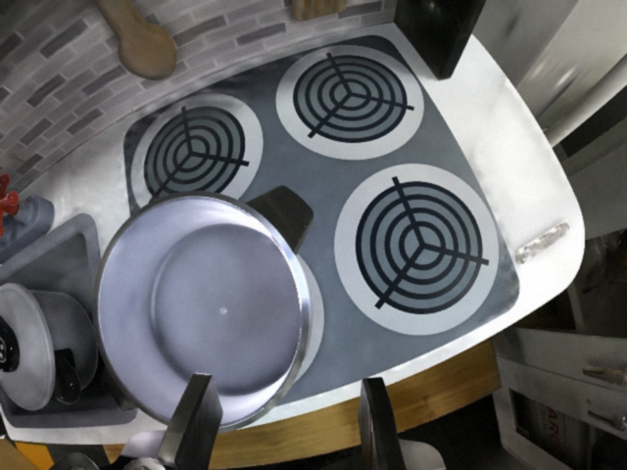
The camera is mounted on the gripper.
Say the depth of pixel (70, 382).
18.0 cm
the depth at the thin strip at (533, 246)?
18.0 cm
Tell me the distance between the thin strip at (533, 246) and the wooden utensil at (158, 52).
31.3 cm
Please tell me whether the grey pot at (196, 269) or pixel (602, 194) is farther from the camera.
Pixel (602, 194)
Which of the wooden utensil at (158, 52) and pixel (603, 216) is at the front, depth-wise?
The wooden utensil at (158, 52)
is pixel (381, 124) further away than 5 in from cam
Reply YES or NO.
YES
